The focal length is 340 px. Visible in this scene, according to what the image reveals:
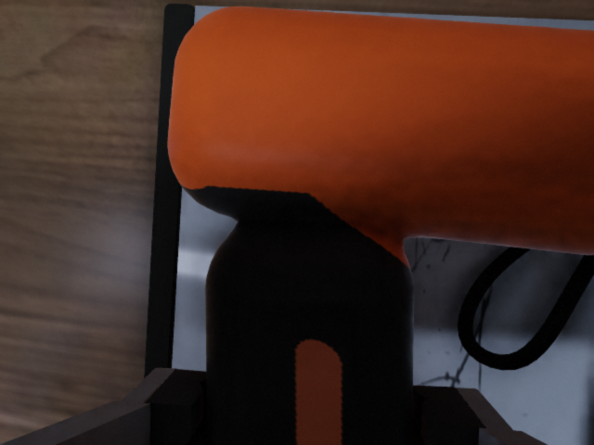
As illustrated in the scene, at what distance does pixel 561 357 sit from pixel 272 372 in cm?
11.7

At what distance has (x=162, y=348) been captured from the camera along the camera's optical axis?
0.130 m

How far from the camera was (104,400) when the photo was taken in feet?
0.479

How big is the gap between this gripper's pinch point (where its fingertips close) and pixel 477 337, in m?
0.073

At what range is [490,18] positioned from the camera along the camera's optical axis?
117mm

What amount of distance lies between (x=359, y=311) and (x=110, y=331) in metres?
0.128

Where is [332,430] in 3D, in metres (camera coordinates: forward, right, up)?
(0.061, 0.006, -0.037)

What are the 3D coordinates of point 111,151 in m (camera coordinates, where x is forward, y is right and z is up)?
(0.140, -0.077, 0.029)

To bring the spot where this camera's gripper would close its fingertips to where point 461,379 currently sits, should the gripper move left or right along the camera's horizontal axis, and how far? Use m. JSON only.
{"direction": "right", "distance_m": 0.057}

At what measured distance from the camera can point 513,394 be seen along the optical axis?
0.402ft

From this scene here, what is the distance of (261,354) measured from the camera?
0.061 metres

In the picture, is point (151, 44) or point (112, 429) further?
point (151, 44)

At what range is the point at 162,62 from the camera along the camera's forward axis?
0.414 ft

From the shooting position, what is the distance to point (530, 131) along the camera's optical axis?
57mm

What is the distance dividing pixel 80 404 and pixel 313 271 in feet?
0.484

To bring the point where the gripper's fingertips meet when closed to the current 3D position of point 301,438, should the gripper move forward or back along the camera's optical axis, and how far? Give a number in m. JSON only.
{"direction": "back", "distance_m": 0.022}

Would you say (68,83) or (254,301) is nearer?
(254,301)

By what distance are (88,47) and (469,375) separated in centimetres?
19.6

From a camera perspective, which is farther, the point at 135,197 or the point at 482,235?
the point at 135,197

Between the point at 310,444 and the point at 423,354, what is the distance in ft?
0.254

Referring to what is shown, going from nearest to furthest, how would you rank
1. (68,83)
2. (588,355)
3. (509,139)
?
1. (509,139)
2. (588,355)
3. (68,83)

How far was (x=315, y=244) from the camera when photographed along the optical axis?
0.209 ft

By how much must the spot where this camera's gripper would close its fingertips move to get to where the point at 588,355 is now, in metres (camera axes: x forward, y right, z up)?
(0.036, 0.100, -0.002)

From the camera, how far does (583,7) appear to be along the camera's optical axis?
4.88 inches

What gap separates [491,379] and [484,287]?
0.120 ft

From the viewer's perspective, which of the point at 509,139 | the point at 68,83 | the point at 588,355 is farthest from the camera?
the point at 68,83

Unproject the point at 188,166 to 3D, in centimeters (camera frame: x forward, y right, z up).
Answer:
(6.4, -2.1, 1.1)
